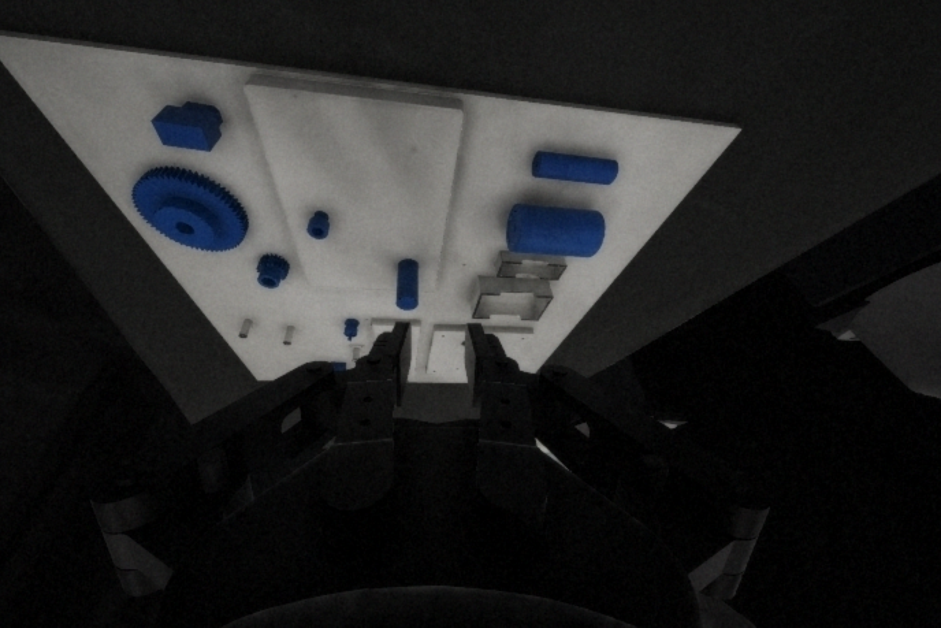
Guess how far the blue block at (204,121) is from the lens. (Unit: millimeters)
159 mm
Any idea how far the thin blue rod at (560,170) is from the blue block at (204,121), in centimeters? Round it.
19 cm
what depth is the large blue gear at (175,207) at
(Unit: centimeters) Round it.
20 cm
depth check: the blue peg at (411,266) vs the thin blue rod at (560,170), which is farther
the blue peg
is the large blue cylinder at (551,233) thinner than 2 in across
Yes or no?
yes
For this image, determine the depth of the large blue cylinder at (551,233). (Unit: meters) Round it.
0.21 m
